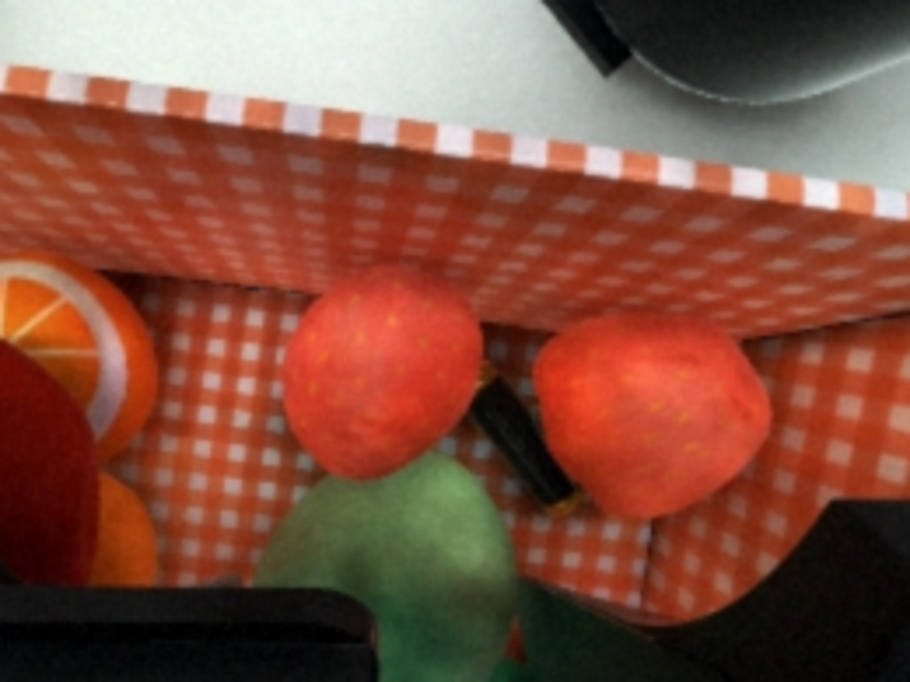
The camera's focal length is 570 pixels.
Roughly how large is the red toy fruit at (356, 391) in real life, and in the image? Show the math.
Real size ≈ 5.4 cm
Endpoints: (301, 447), (458, 290)
Size in the image = √((458 − 301)² + (447 − 290)²) = 222 px
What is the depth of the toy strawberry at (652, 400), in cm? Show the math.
Real size ≈ 4.9 cm
Endpoints: (557, 464), (734, 346)
Size in the image = √((734 − 557)² + (464 − 346)²) = 213 px
Distance from the camera = focal length × real size ÷ size in the image = 570 × 4.9 ÷ 213 = 13.1 cm
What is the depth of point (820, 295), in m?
0.114
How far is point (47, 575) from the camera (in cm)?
9.6
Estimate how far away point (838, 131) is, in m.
0.178
